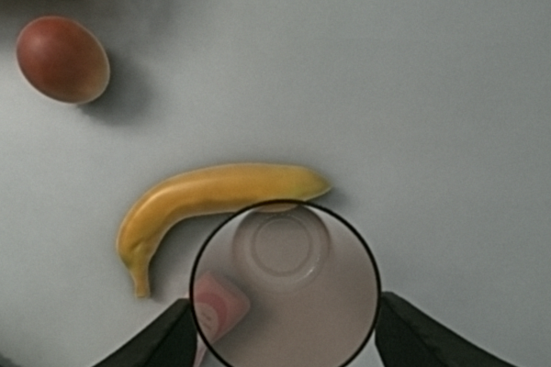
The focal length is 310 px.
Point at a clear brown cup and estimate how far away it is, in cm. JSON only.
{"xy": [256, 288], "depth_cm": 19.9}
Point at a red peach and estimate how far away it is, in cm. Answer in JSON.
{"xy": [75, 62], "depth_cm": 23.3}
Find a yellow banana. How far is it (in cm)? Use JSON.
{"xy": [188, 186], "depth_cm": 23.8}
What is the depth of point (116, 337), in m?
0.280
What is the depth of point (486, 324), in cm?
26.1
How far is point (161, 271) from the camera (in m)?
0.278
